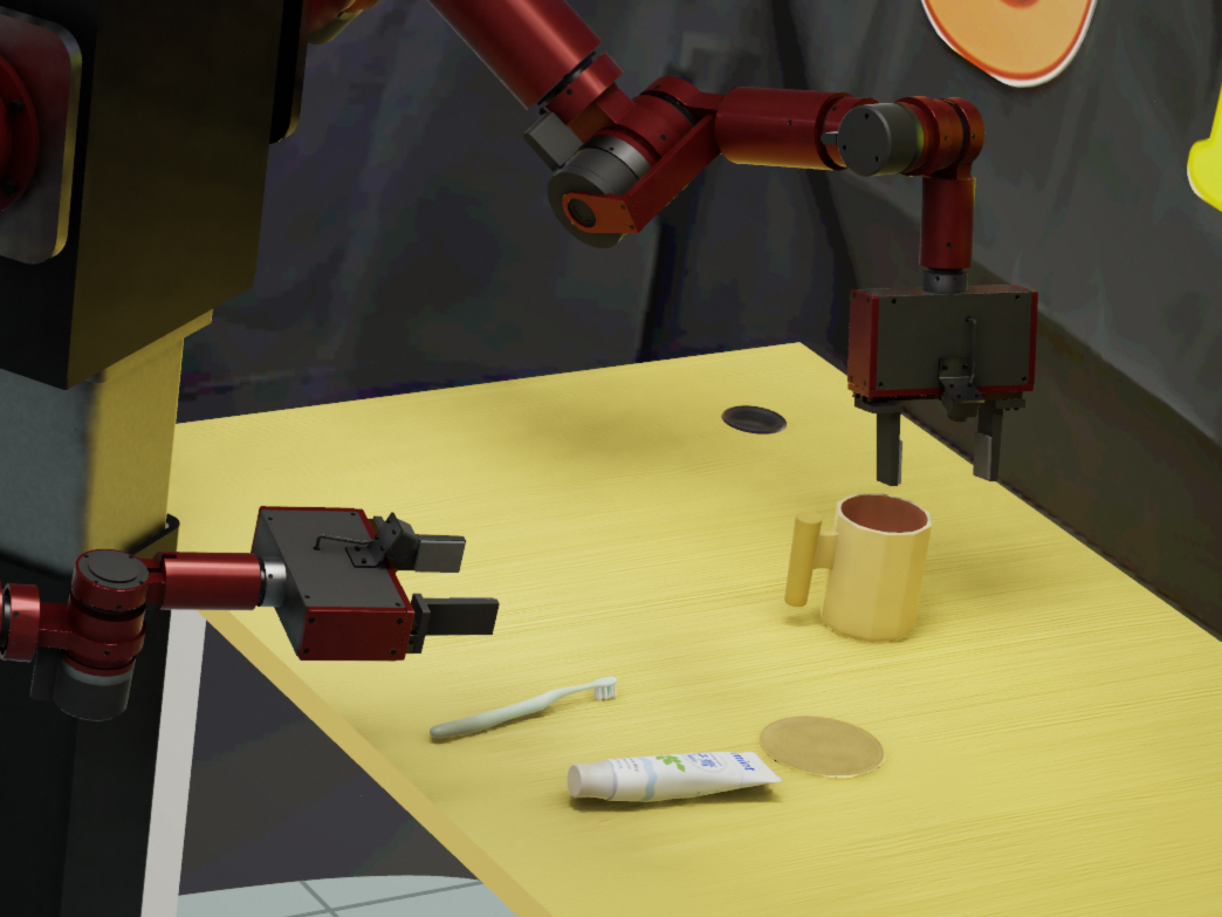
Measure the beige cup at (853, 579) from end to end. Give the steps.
Real span ≈ 12.2 cm
Opposite edges: (844, 635), (868, 493)
Span in the image = √((868 − 844)² + (635 − 493)²) = 144 px
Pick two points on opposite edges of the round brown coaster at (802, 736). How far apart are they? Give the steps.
Real span ≈ 10.0 cm
Opposite edges: (759, 736), (884, 757)
Span in the image = √((884 − 759)² + (757 − 736)²) = 127 px
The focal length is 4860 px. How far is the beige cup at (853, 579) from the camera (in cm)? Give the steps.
Depth = focal length × real span / span in the image = 4860 × 12.2 / 144 = 411.8 cm
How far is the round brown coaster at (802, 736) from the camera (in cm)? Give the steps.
Depth = focal length × real span / span in the image = 4860 × 10.0 / 127 = 382.7 cm
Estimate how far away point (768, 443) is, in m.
4.370
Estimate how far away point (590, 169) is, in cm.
401.9
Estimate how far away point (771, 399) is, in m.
4.460
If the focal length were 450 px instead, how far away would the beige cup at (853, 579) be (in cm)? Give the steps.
Depth = focal length × real span / span in the image = 450 × 12.2 / 144 = 38.1 cm
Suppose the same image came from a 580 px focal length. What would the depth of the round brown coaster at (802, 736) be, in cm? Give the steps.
Depth = focal length × real span / span in the image = 580 × 10.0 / 127 = 45.7 cm
